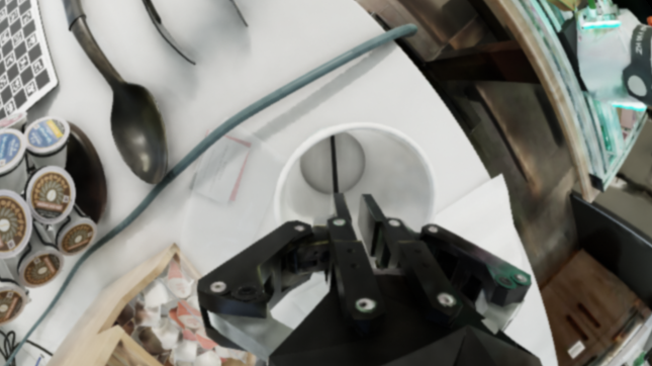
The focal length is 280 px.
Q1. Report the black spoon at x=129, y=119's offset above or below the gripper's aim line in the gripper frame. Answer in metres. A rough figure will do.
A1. Up by 0.06 m.

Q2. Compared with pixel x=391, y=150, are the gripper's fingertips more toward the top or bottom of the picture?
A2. Bottom.

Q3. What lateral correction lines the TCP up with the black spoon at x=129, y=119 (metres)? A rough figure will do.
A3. Left by 0.20 m.

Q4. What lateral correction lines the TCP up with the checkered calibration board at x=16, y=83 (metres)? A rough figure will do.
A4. Left by 0.37 m.

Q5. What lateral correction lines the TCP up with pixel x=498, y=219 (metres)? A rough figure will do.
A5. Right by 0.20 m.

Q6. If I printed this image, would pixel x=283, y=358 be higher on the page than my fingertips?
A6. No.

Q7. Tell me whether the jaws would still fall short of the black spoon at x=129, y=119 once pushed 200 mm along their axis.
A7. No.

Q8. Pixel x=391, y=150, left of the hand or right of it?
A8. Right.

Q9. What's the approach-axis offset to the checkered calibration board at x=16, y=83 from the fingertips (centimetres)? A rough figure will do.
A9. 8 cm.

